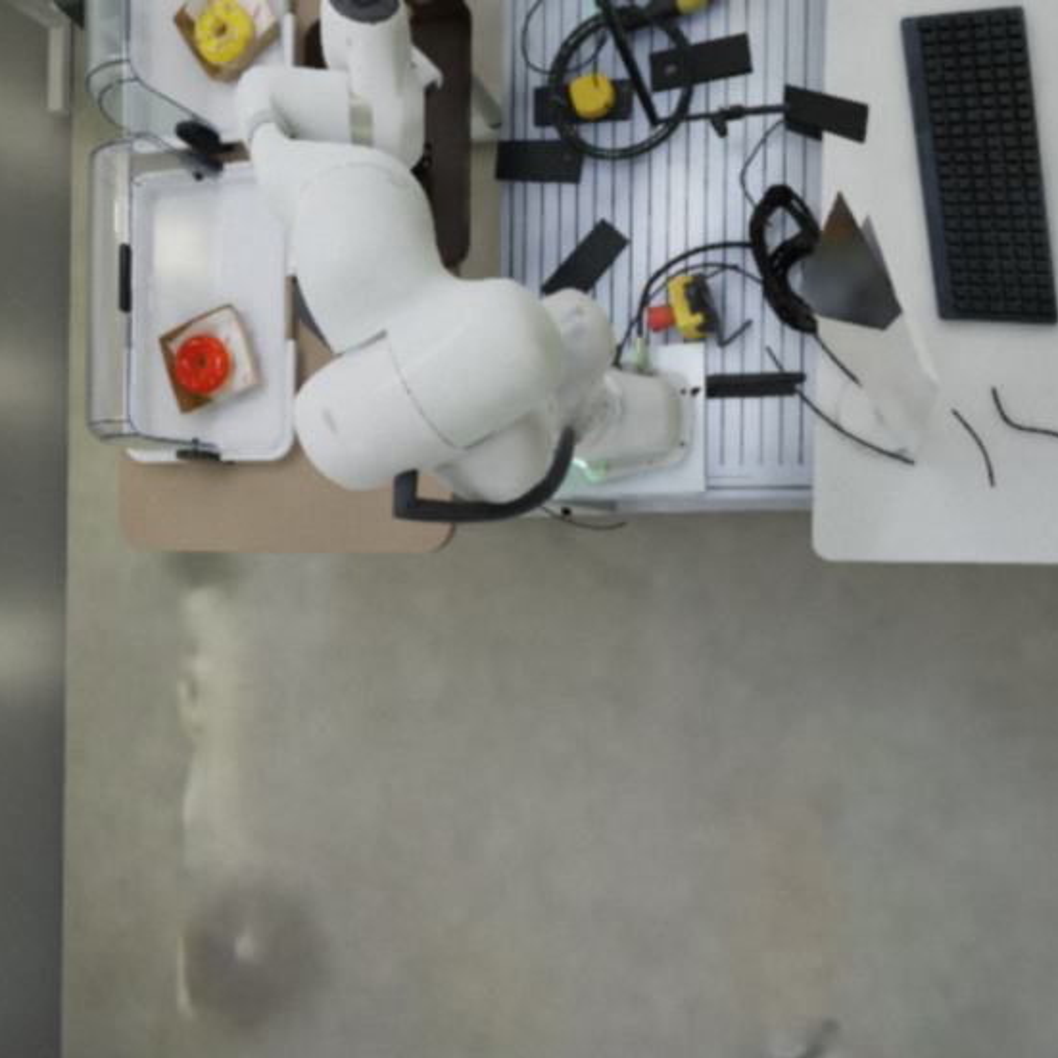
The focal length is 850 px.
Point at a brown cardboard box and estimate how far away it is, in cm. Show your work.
Location: (187, 402)
Opposite edges: (168, 374), (251, 343)
Span in the image = sqrt((251 - 168)^2 + (374 - 343)^2) = 89 px
True span ≈ 14.6 cm
Distance = focal length * true span / span in the image = 850 * 14.6 / 89 = 139.4 cm
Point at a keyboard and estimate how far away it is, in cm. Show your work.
Location: (989, 121)
Opposite edges: (961, 11), (996, 322)
Span in the image = sqrt((996 - 961)^2 + (322 - 11)^2) = 313 px
True span ≈ 42.5 cm
Distance = focal length * true span / span in the image = 850 * 42.5 / 313 = 115.4 cm
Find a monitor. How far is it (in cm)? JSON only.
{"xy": [870, 308], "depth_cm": 78.7}
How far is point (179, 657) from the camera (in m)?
2.438
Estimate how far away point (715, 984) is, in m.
2.069
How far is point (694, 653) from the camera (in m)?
2.080
